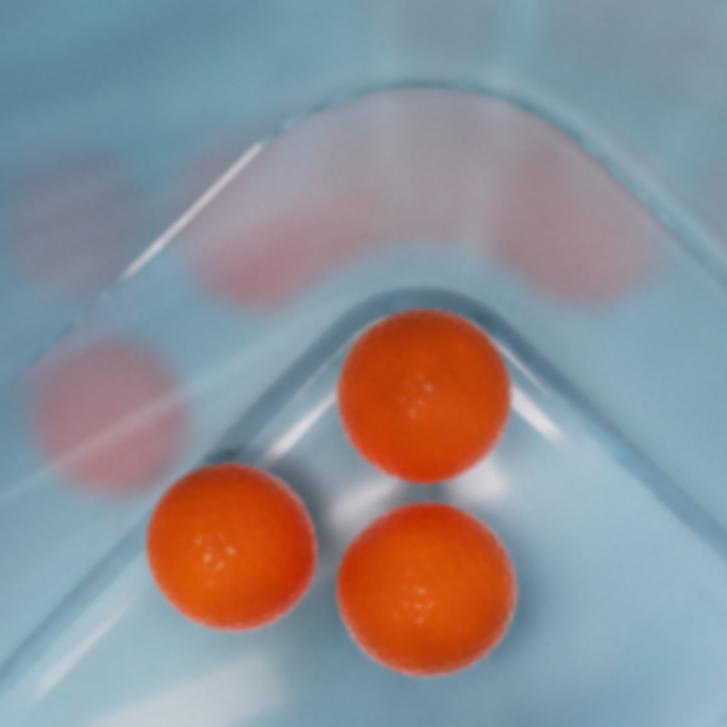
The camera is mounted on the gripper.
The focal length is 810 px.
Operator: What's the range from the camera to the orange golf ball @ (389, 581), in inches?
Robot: Its depth is about 6.9 inches.
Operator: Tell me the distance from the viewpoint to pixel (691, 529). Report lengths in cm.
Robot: It's roughly 21.5 centimetres from the lens.
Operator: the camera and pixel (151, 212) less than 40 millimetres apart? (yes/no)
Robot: no
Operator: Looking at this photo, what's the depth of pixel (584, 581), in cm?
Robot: The depth is 21.6 centimetres.
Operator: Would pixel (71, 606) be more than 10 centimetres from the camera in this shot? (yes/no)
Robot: yes
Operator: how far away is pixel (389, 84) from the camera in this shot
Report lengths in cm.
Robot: 9.8 centimetres.
